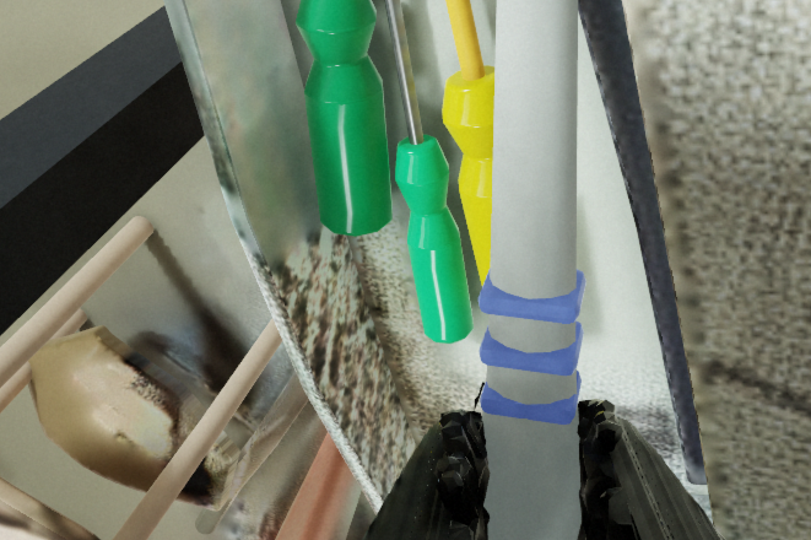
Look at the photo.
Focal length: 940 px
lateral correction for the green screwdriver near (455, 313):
left
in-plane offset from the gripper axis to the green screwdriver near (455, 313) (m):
0.016 to the left, 0.116 down
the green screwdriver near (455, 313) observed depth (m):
0.294
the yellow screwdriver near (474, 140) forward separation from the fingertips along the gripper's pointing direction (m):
0.164
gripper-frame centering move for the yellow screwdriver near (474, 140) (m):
0.009 to the left, 0.050 down
